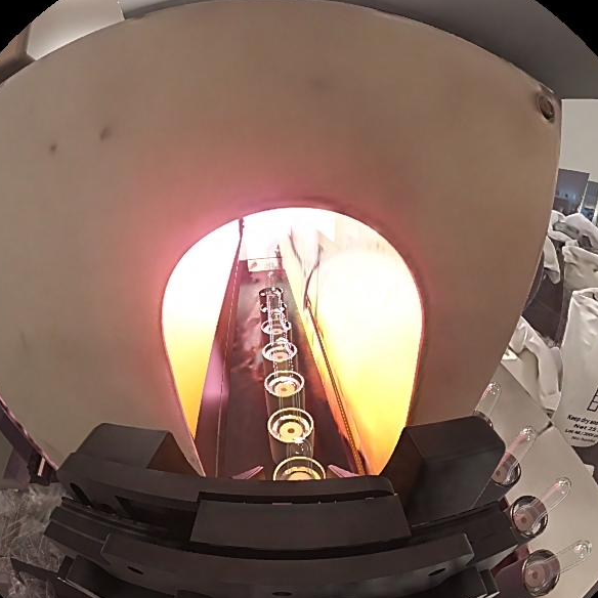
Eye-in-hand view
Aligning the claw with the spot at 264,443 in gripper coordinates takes 0.037 m left and 0.118 m down.
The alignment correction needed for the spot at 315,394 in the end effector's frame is 0.031 m right and 0.102 m down.
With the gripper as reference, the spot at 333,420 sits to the right.
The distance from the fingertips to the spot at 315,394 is 0.252 m.
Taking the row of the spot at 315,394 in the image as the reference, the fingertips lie below it.
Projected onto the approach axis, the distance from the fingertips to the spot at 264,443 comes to 0.143 m.
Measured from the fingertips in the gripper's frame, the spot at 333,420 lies 0.051 m right, 0.109 m down and 0.178 m forward.
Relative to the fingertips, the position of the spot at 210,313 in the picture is higher.
